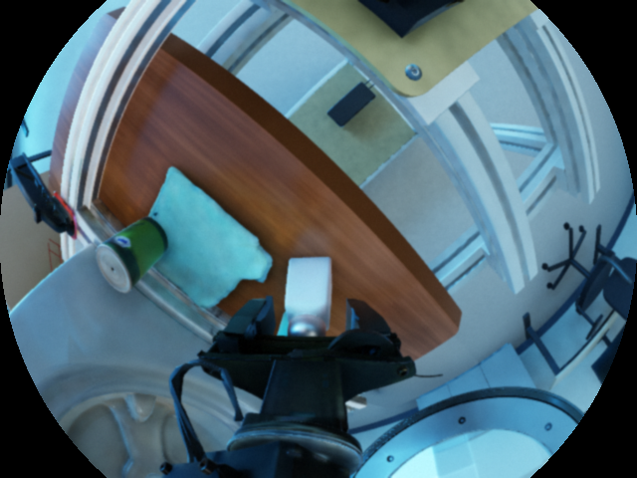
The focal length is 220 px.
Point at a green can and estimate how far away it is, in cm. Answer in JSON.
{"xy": [123, 254], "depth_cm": 11.6}
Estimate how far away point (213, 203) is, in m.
0.154
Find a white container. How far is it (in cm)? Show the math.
Pixel: (304, 280)
Endpoints: (285, 293), (331, 293)
Apparent size = 331 - 285 = 46 px
Physical size ~ 3.2 cm
Distance = focal length * physical size / apparent size = 220 * 3.2 / 46 = 15.3 cm
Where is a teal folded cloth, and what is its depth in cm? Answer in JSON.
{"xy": [215, 262], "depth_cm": 17.9}
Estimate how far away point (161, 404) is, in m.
0.162
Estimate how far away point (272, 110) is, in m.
0.146
